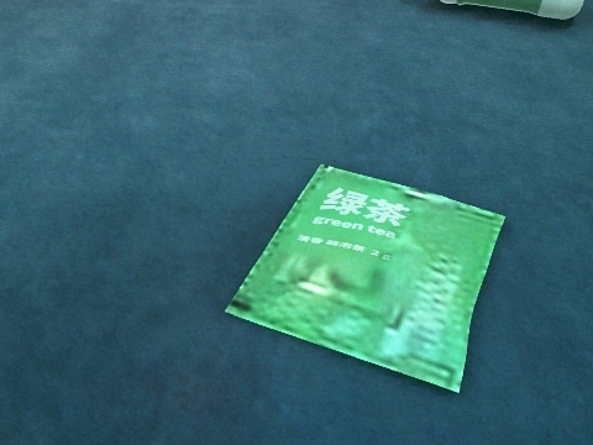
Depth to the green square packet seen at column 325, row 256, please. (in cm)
About 20.9 centimetres.
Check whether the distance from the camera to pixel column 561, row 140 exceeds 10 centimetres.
Yes.
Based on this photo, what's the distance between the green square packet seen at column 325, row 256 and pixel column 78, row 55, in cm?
About 25.3 centimetres.
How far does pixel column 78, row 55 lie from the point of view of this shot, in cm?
About 35.1 centimetres.
